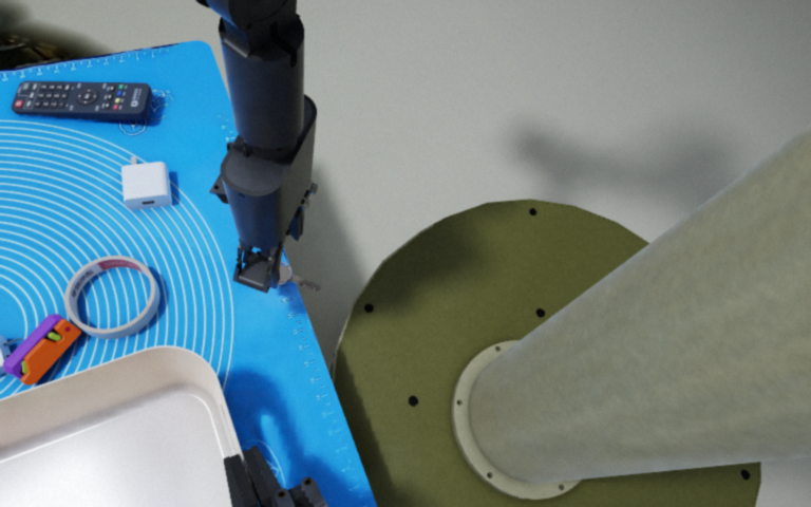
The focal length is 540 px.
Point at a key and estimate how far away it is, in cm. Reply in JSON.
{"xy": [285, 269], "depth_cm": 62.0}
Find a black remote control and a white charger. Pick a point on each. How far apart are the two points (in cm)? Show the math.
Black remote control: pixel (89, 100), depth ≈ 64.4 cm
White charger: pixel (137, 181), depth ≈ 60.8 cm
Offset in the image plane ≈ 12.6 cm
Depth offset = 64.4 - 60.8 = 3.6 cm
Straight-line distance = √(offset in the image plane² + depth offset²) = √(12.6² + 3.6²) = 13.1 cm
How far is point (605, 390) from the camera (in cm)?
37.2
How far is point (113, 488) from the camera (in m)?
0.50
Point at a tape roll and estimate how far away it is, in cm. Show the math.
Pixel: (110, 263)
Edge pixels: (93, 260), (130, 334)
Size in the image = √((130 - 93)² + (334 - 260)²) = 83 px
True size ≈ 8.8 cm
Distance = focal length · true size / size in the image = 540 · 8.8 / 83 = 57.3 cm
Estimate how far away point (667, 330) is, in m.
0.30
